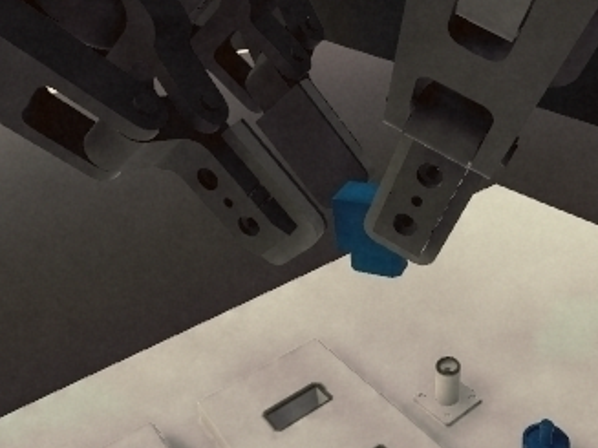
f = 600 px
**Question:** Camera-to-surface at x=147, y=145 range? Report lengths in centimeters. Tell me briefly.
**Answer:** The surface at x=147, y=145 is at a depth of 14.4 cm.

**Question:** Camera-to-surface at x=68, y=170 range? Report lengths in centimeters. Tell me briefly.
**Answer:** The surface at x=68, y=170 is at a depth of 45.1 cm.

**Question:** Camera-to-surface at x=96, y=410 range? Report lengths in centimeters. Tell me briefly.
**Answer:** The surface at x=96, y=410 is at a depth of 22.7 cm.

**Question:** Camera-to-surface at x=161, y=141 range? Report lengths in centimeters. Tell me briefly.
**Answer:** The surface at x=161, y=141 is at a depth of 14.6 cm.

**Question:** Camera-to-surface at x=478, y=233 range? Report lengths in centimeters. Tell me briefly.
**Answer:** The surface at x=478, y=233 is at a depth of 29.8 cm.

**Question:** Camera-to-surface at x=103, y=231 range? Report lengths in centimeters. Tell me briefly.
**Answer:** The surface at x=103, y=231 is at a depth of 36.3 cm.

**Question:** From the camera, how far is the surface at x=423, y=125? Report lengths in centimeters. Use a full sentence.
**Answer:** The distance between the lens and the surface at x=423, y=125 is 11.4 cm.

